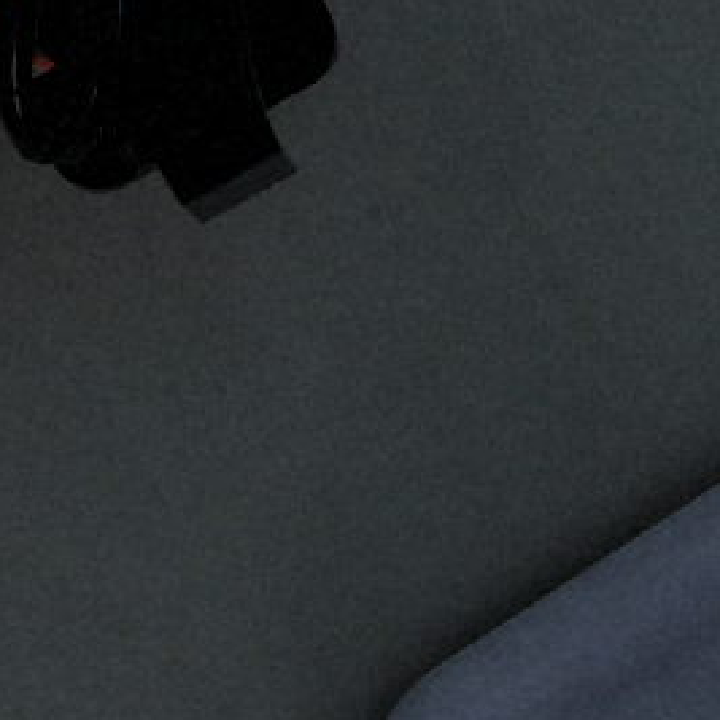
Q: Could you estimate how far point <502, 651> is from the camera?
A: 33.3 inches
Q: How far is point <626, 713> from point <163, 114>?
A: 6.7 inches
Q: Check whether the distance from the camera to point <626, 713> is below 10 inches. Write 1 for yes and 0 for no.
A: 0
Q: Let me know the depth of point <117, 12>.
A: 26.9 inches
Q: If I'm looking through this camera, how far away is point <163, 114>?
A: 30.0 inches
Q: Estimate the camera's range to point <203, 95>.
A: 29.9 inches
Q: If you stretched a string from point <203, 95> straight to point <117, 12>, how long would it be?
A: 3.1 inches
